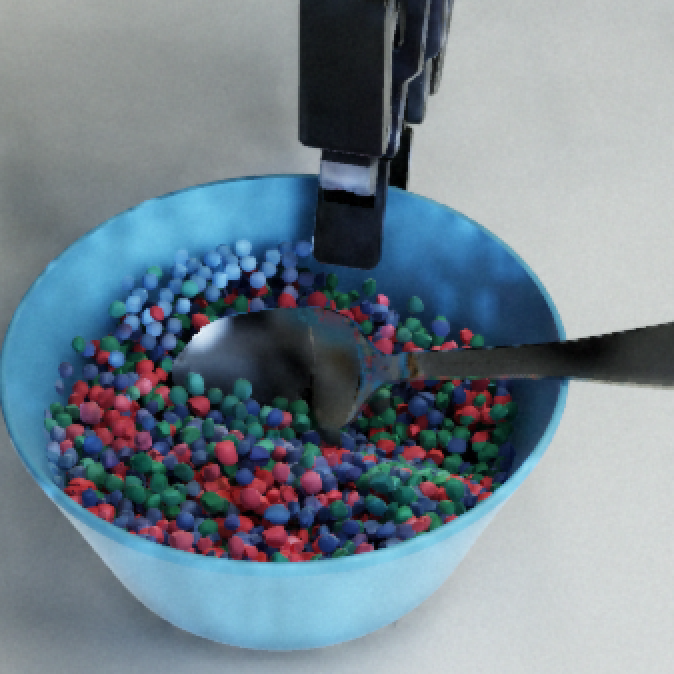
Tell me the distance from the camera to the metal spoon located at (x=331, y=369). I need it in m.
1.24 meters
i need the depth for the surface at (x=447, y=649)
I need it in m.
1.20 meters
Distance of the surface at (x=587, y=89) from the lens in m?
1.40 meters
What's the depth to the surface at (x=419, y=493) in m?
1.20 meters
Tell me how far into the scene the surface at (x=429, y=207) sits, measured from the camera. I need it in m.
1.25 meters
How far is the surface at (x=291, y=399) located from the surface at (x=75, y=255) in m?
0.08 meters
